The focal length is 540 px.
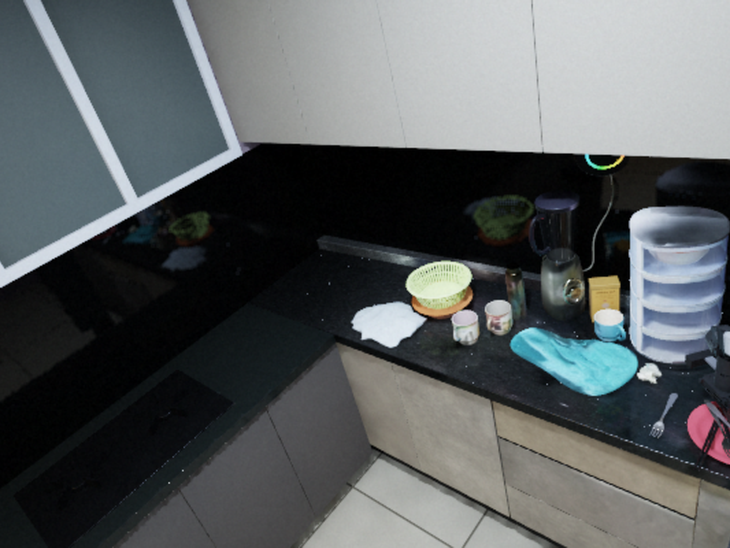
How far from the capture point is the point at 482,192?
2.119 m

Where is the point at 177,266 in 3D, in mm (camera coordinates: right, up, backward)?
(-806, 32, -2297)

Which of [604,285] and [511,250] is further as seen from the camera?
[511,250]

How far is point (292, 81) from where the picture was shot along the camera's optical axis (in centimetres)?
199.5

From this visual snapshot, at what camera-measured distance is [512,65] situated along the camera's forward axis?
4.721ft

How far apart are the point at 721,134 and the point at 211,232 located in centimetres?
187.4

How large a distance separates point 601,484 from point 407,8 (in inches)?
60.42

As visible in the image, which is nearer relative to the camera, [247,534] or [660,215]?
[660,215]

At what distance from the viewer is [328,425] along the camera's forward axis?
7.717ft

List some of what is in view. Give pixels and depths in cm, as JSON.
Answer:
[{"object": "white cloth", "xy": [386, 332], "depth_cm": 210.7}, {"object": "turquoise cloth", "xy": [600, 369], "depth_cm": 174.1}, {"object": "drawer", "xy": [527, 430], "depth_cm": 180.4}]

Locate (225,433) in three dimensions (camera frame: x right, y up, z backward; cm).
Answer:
(-49.5, -56.5, -190.4)

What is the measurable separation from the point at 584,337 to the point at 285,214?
1.490 metres

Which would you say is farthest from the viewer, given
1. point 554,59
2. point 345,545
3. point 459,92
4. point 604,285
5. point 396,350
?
point 345,545

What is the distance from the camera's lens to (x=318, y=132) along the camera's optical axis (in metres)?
2.055

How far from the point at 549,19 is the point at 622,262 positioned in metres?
0.938

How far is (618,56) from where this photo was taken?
127.3cm

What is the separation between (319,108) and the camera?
198.2cm

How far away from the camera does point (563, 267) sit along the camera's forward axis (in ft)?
6.183
